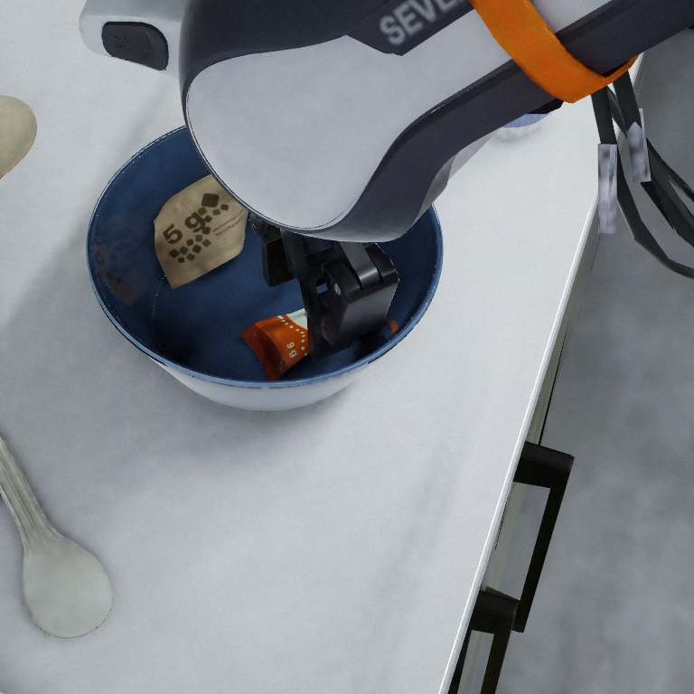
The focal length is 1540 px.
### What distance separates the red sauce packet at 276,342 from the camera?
0.791 metres

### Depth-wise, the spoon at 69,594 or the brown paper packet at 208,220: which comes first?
The spoon

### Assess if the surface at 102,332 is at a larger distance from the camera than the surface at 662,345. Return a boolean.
False

